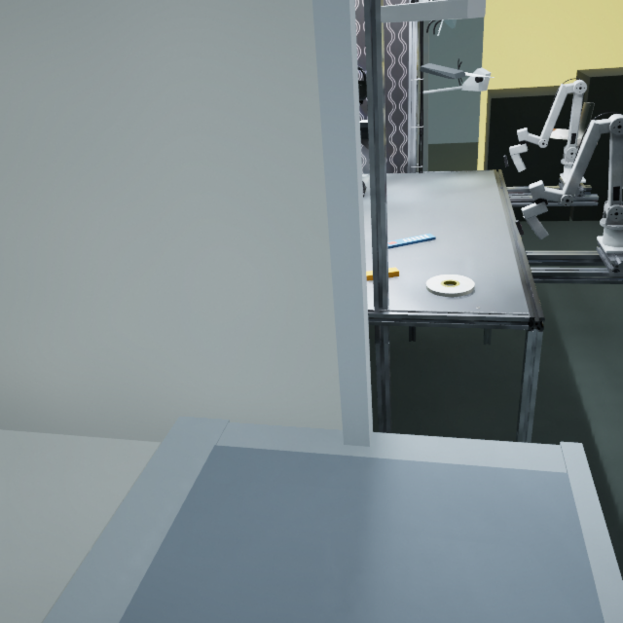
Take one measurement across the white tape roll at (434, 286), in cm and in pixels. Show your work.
Actual span ≈ 10.8 cm
Edge pixels: (426, 285), (474, 285)
Span in pixels = 474 - 426 = 48 px
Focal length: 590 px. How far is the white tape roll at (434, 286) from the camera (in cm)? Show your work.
Distance from the camera = focal length * actual span / span in pixels = 590 * 10.8 / 48 = 132.8 cm
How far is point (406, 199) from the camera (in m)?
2.007
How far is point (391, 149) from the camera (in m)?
2.294
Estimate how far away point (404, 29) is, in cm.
209.4
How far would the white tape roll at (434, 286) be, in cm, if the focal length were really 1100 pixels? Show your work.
Distance from the camera = focal length * actual span / span in pixels = 1100 * 10.8 / 48 = 247.5 cm
